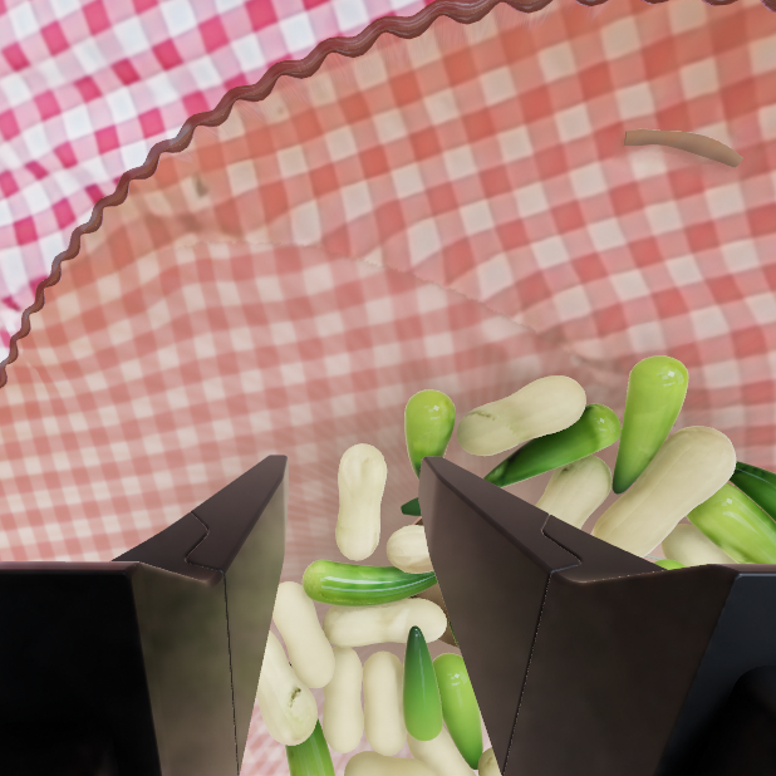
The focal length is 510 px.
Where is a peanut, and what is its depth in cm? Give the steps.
Pixel: (556, 394)
Endpoints: (457, 438), (584, 392)
Apparent size = sqrt((584 - 457)^2 + (438 - 392)^2) = 135 px
Physical size ≈ 3.6 cm
Distance from the camera = focal length * physical size / apparent size = 510 * 3.6 / 135 = 13.6 cm
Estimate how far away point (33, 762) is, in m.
0.04
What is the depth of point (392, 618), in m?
0.17
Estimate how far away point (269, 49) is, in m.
0.14
